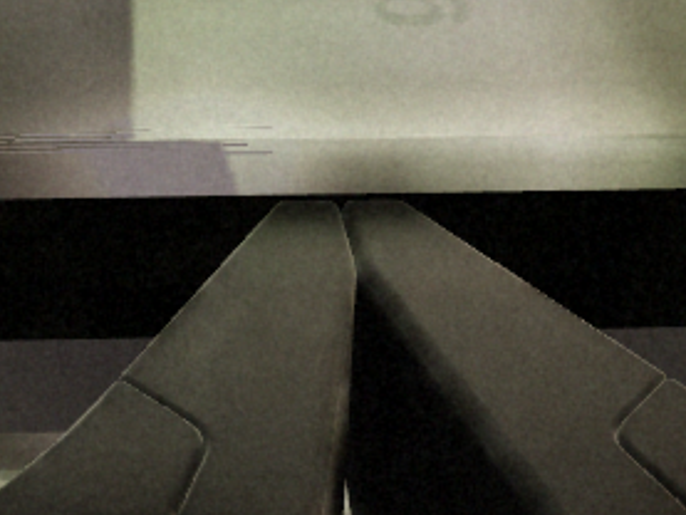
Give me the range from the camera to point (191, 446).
0.070 metres
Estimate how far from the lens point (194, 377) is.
0.077 metres
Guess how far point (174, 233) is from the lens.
0.218 metres
